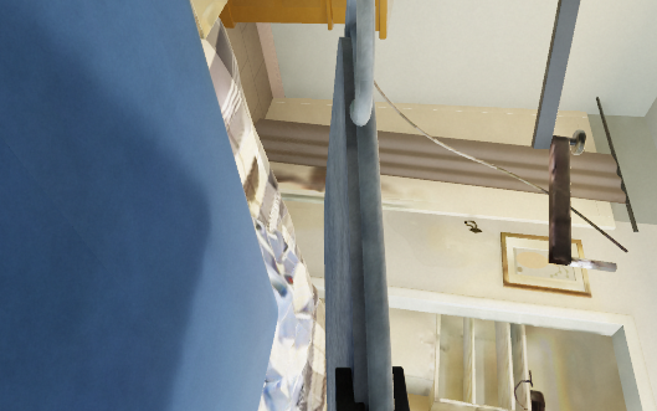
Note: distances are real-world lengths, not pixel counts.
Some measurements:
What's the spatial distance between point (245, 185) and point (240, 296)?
0.425 meters
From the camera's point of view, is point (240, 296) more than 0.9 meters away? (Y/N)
N
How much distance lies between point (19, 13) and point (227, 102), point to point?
0.560 meters
